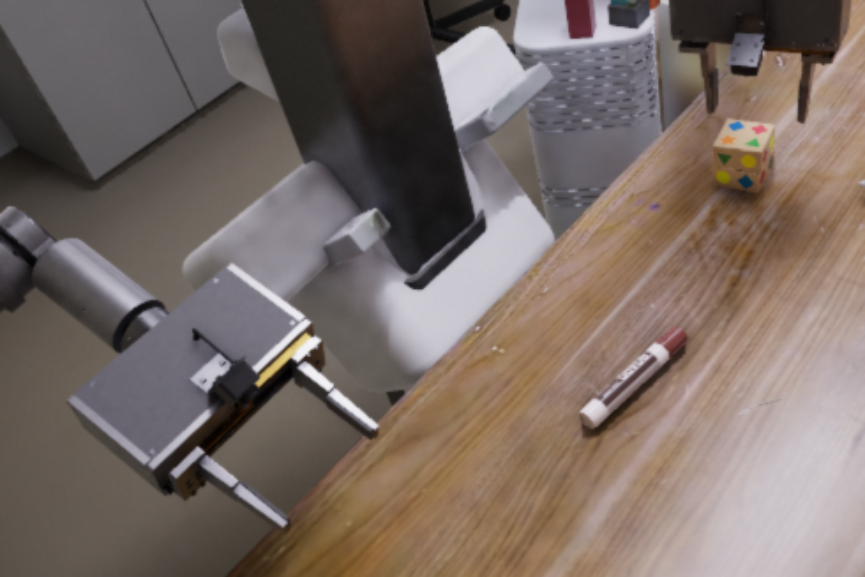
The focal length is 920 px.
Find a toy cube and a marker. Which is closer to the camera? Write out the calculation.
Toy cube: pixel (733, 164), depth ~ 93.0 cm
Marker: pixel (646, 364), depth ~ 78.2 cm
Comparison: 78.2 < 93.0
Closer to the camera: marker
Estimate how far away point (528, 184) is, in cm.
244.7
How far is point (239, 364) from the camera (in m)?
0.613
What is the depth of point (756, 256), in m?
0.877
